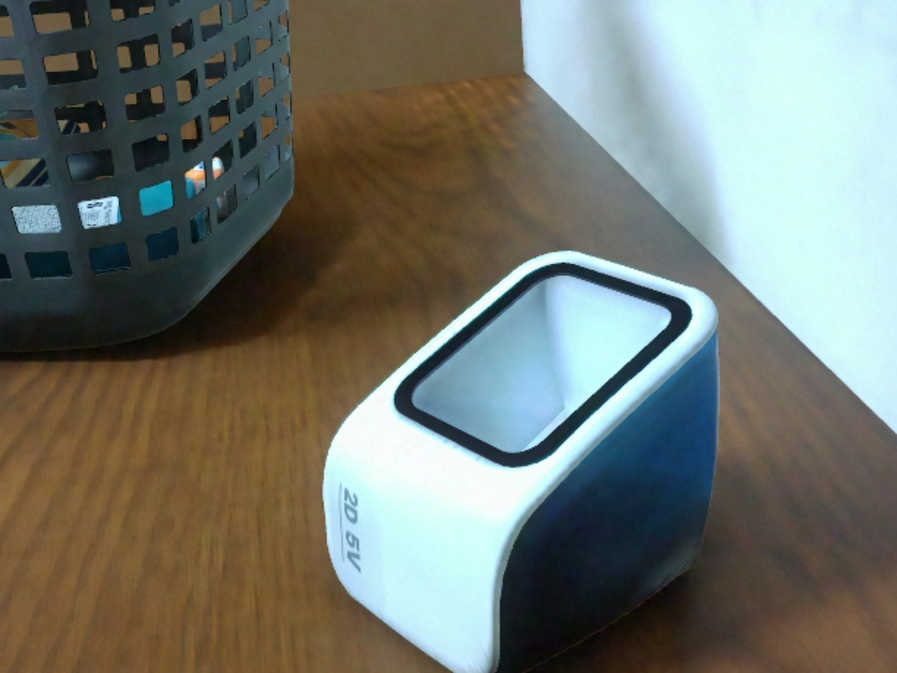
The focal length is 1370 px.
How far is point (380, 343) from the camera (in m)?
0.65
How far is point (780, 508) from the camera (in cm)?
47.7
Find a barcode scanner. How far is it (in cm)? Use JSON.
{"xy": [606, 411], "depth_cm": 39.5}
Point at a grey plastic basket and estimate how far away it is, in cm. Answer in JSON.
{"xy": [197, 270], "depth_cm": 66.2}
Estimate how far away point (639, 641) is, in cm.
41.7
